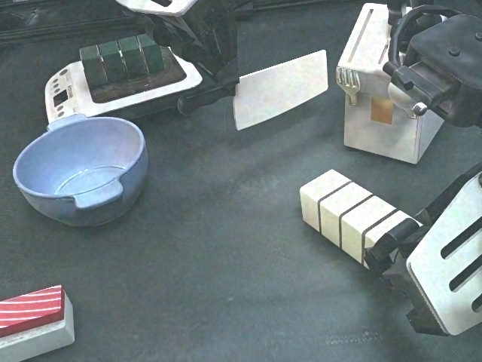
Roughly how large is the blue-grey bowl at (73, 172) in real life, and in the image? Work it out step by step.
Physical size ~ 12.0 cm
Edges: (42, 213), (131, 122)
Size in the image = sqrt((131 - 42)**2 + (213 - 122)**2) = 127 px
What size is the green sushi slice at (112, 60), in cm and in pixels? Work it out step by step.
Physical size ~ 4.9 cm
Edges: (107, 42), (118, 81)
Size in the image = sqrt((118 - 107)**2 + (81 - 42)**2) = 41 px
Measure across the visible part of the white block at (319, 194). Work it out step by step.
Physical size ~ 4.9 cm
Edges: (304, 220), (334, 170)
Size in the image = sqrt((334 - 304)**2 + (220 - 170)**2) = 58 px
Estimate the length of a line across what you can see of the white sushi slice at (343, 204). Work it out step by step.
Physical size ~ 4.9 cm
Edges: (324, 235), (356, 184)
Size in the image = sqrt((356 - 324)**2 + (235 - 184)**2) = 60 px
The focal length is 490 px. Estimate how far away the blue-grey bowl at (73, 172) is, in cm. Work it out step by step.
Depth = focal length * physical size / size in the image = 490 * 12.0 / 127 = 46.3 cm
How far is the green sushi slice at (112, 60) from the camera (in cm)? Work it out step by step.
Depth = focal length * physical size / size in the image = 490 * 4.9 / 41 = 58.6 cm
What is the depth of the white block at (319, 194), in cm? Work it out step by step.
Depth = focal length * physical size / size in the image = 490 * 4.9 / 58 = 41.4 cm
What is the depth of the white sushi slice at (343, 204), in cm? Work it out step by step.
Depth = focal length * physical size / size in the image = 490 * 4.9 / 60 = 40.0 cm
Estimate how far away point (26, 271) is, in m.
0.419
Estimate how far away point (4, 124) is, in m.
0.617
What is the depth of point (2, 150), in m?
0.571
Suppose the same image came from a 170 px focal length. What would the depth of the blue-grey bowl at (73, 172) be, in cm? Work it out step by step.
Depth = focal length * physical size / size in the image = 170 * 12.0 / 127 = 16.1 cm
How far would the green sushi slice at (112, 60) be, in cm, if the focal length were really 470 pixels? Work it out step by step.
Depth = focal length * physical size / size in the image = 470 * 4.9 / 41 = 56.2 cm
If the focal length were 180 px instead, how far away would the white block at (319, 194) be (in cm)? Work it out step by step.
Depth = focal length * physical size / size in the image = 180 * 4.9 / 58 = 15.2 cm
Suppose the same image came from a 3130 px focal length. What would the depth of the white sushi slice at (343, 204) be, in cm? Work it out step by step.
Depth = focal length * physical size / size in the image = 3130 * 4.9 / 60 = 255.6 cm
